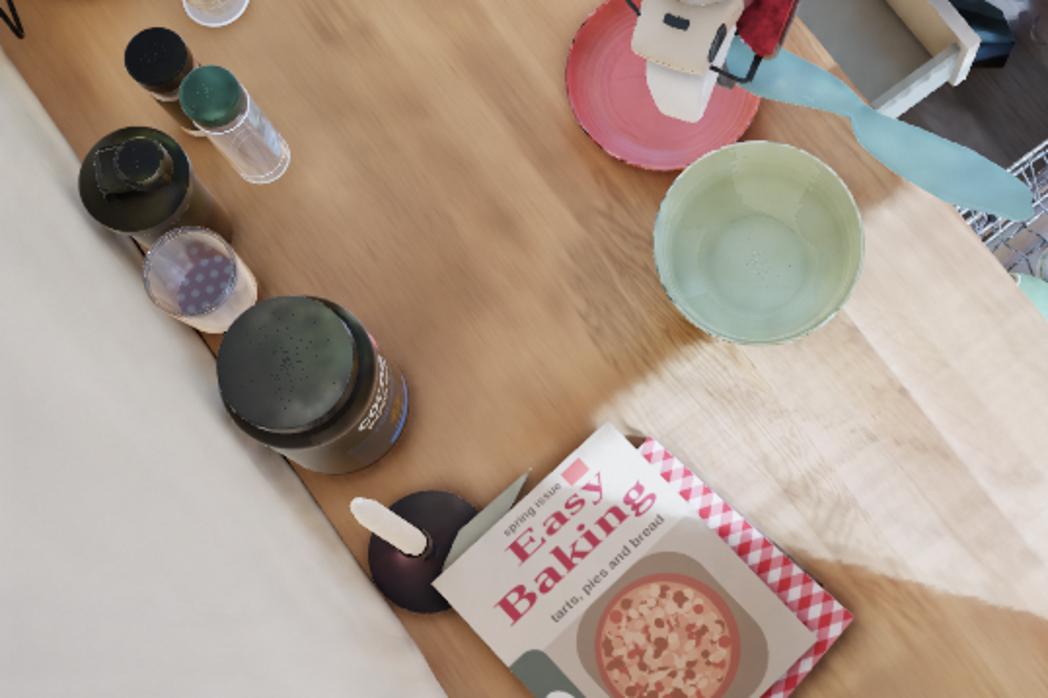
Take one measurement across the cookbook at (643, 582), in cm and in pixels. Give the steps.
Real size ≈ 21.7 cm
Opposite edges: (530, 692), (706, 522)
Apparent size = √((706 - 530)² + (692 - 522)²) = 245 px
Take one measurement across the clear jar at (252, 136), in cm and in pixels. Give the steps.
Real size ≈ 5.2 cm
Opposite edges: (225, 157), (270, 123)
Apparent size = √((270 - 225)² + (157 - 123)²) = 56 px
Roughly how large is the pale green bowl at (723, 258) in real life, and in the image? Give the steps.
Real size ≈ 19.5 cm
Opposite edges: (685, 169), (833, 317)
Apparent size = √((833 - 685)² + (317 - 169)²) = 209 px
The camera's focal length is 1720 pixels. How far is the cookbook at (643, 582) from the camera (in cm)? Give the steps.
Depth = focal length · real size / apparent size = 1720 · 21.7 / 245 = 152.3 cm
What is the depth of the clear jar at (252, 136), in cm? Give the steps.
Depth = focal length · real size / apparent size = 1720 · 5.2 / 56 = 159.7 cm
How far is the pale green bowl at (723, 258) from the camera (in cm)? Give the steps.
Depth = focal length · real size / apparent size = 1720 · 19.5 / 209 = 160.5 cm
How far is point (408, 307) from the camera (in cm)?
165.7
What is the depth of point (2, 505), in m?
0.707
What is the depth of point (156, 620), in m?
0.810
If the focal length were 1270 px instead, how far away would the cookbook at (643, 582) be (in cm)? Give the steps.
Depth = focal length · real size / apparent size = 1270 · 21.7 / 245 = 112.5 cm
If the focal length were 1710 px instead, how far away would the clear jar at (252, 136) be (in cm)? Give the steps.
Depth = focal length · real size / apparent size = 1710 · 5.2 / 56 = 158.8 cm
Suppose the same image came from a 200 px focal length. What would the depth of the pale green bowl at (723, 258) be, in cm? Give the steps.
Depth = focal length · real size / apparent size = 200 · 19.5 / 209 = 18.7 cm
